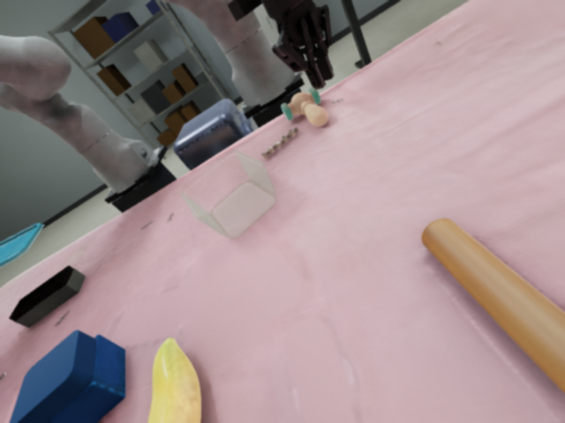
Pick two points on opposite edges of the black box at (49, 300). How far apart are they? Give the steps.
True span ~ 5.2 cm
Edge pixels: (39, 286), (55, 309)
Span in pixels = sqrt((55 - 39)**2 + (309 - 286)**2) = 28 px
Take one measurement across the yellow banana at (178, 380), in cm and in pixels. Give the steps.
True span ~ 3.7 cm
Edge pixels: (152, 380), (198, 380)
Span in pixels = 198 - 152 = 46 px
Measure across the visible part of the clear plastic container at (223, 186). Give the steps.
True span ~ 10.2 cm
Edge pixels: (198, 220), (265, 167)
Span in pixels = sqrt((265 - 198)**2 + (220 - 167)**2) = 85 px
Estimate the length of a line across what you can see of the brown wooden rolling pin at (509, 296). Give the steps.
True span ~ 2.7 cm
Edge pixels: (490, 315), (526, 281)
Span in pixels = sqrt((526 - 490)**2 + (315 - 281)**2) = 50 px
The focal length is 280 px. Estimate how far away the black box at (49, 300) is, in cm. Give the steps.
Depth = focal length * true span / span in pixels = 280 * 5.2 / 28 = 52.0 cm
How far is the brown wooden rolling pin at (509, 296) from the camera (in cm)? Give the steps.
Depth = focal length * true span / span in pixels = 280 * 2.7 / 50 = 15.1 cm
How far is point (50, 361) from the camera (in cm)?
27.6
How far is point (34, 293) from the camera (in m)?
0.504
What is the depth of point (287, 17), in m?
0.415
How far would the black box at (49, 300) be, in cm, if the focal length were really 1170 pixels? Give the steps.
Depth = focal length * true span / span in pixels = 1170 * 5.2 / 28 = 217.3 cm
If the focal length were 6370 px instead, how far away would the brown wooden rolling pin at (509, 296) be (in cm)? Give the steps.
Depth = focal length * true span / span in pixels = 6370 * 2.7 / 50 = 344.0 cm
